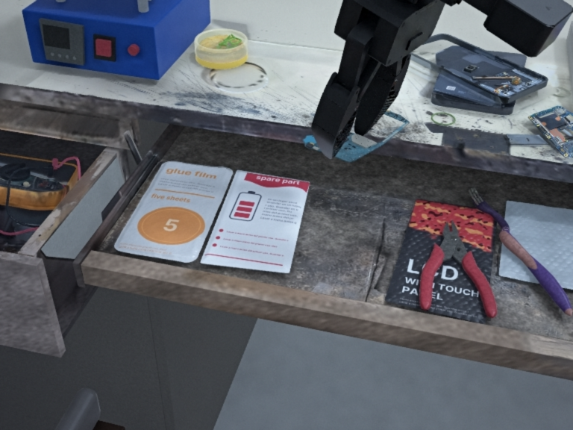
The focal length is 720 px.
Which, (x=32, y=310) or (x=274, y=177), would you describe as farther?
(x=274, y=177)

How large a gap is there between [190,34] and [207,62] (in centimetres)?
5.7

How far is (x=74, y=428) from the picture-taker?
0.730 metres

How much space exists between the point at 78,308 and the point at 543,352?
51.5cm

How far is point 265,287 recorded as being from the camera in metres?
0.700

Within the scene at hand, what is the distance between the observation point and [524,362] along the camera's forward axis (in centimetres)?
64.9

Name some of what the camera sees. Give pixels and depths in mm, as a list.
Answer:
- red handled flush cutters [442, 254]: 737 mm
- dark phone component [450, 87]: 838 mm
- white red packet [243, 225]: 772 mm
- purple brush [515, 245]: 738 mm
- white orange packet [174, 225]: 769 mm
- black phone housing [509, 109]: 809 mm

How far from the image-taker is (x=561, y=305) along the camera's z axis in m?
0.679

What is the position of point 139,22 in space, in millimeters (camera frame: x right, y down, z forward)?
(-168, -220, 819)

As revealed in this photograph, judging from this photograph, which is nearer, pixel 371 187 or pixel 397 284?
pixel 397 284

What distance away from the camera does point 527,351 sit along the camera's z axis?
64.1 cm

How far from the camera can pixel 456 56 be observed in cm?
90.6

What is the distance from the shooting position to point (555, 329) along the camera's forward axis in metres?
0.672

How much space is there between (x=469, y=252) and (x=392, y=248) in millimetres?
79

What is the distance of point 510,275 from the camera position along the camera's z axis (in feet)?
2.370

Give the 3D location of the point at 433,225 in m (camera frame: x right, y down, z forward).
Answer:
(0.160, 0.012, 0.785)

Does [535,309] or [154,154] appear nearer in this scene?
[535,309]

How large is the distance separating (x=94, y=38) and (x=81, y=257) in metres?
0.270
